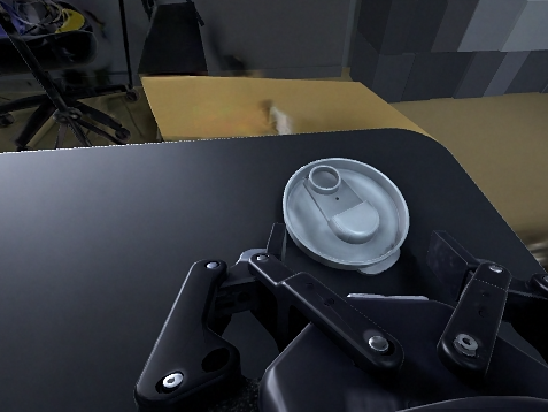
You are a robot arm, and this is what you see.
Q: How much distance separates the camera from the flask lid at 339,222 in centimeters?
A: 16.8 centimeters
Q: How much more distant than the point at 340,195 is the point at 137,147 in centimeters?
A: 6.7 centimeters
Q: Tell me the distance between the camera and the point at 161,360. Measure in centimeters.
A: 7.0 centimeters
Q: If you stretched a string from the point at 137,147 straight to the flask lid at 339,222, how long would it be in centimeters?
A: 19.2 centimeters
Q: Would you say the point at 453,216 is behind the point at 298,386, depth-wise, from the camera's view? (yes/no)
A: Yes
